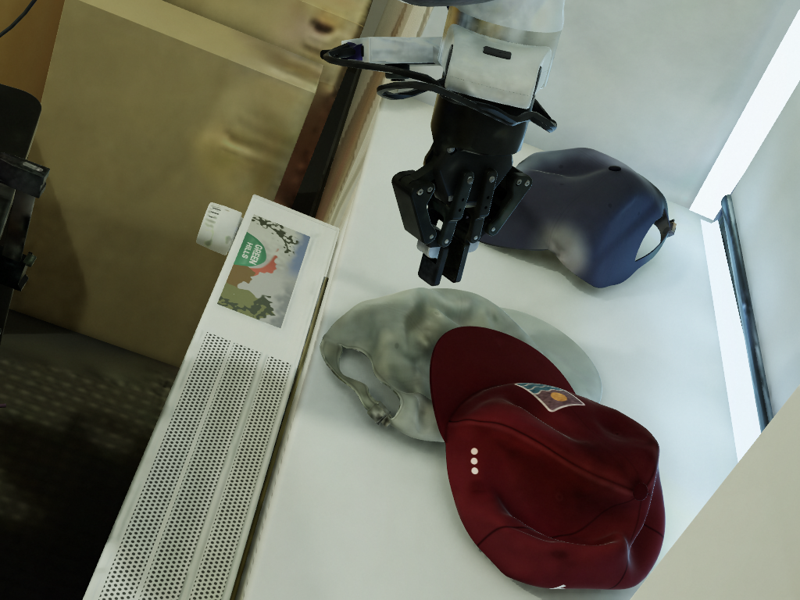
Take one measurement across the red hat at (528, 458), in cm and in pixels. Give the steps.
True size ≈ 17.8 cm
Edges: (446, 466), (659, 447)
Size in the image = √((659 - 446)² + (466 - 447)²) = 214 px
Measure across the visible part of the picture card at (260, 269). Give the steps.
True size ≈ 7.7 cm
Edges: (235, 259), (295, 283)
Size in the image = √((295 - 235)² + (283 - 259)²) = 65 px
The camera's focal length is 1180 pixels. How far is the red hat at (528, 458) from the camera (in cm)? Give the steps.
Depth = focal length · true size / size in the image = 1180 · 17.8 / 214 = 98.1 cm
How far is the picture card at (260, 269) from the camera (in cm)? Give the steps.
Depth = focal length · true size / size in the image = 1180 · 7.7 / 65 = 139.8 cm
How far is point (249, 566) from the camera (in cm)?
106.8
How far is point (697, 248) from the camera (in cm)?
150.6
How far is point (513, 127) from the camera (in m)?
0.910
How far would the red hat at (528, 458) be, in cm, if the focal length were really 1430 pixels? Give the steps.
Depth = focal length · true size / size in the image = 1430 · 17.8 / 214 = 118.9 cm
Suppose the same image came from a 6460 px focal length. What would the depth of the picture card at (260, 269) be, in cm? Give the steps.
Depth = focal length · true size / size in the image = 6460 · 7.7 / 65 = 765.3 cm
